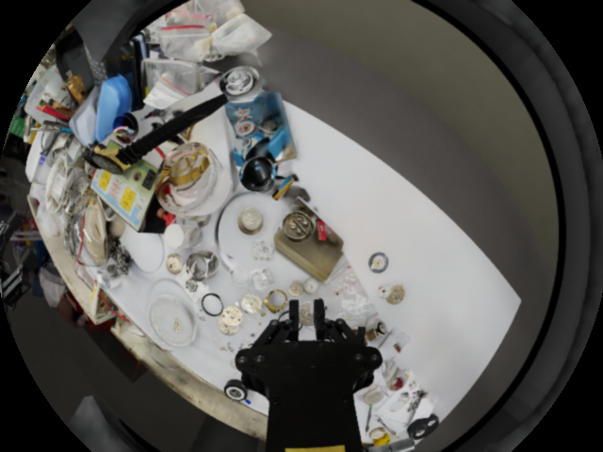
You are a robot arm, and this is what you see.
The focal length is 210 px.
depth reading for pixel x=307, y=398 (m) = 0.083
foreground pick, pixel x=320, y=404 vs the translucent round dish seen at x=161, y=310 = pixel x=320, y=404
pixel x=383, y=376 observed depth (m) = 0.213
